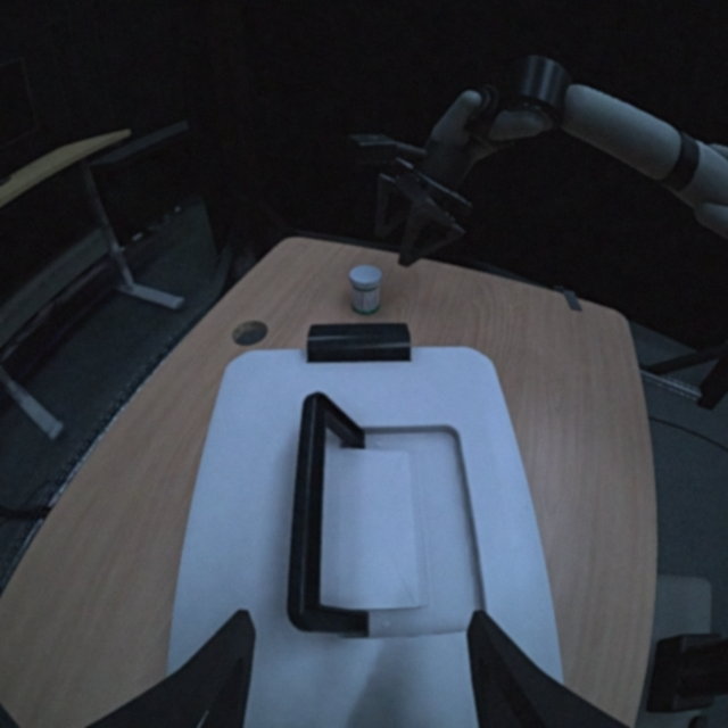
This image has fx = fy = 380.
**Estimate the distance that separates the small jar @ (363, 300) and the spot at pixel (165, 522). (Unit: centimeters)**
In the real scene, the small jar @ (363, 300) and the spot at pixel (165, 522) are separated by 34 cm, point to point.

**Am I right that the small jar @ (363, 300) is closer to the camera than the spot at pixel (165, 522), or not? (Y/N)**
N.

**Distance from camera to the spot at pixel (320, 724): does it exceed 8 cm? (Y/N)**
Y.

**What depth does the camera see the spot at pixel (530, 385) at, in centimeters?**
In camera coordinates, the spot at pixel (530, 385) has a depth of 41 cm.

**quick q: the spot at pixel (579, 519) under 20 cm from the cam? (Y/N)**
N.

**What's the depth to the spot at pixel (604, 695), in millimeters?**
The distance from the camera to the spot at pixel (604, 695) is 176 mm.

